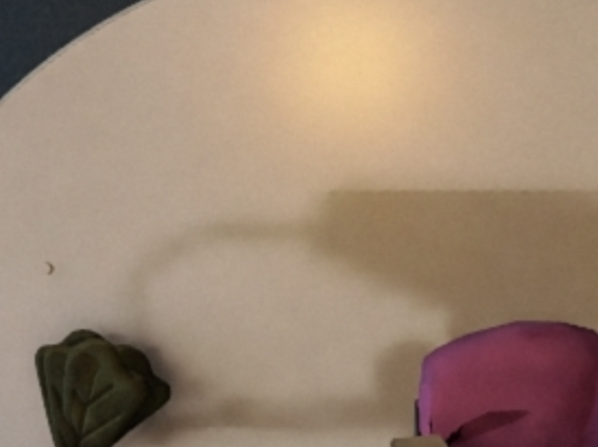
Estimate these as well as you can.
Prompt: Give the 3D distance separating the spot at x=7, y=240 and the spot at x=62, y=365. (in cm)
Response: 8.6 cm

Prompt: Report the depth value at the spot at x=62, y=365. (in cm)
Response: 36.1 cm

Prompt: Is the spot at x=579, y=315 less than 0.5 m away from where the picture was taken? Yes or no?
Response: yes

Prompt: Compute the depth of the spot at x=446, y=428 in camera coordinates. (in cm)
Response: 13.5 cm

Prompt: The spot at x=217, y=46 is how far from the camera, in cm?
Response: 35.7 cm

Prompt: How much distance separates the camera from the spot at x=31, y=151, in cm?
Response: 38.0 cm

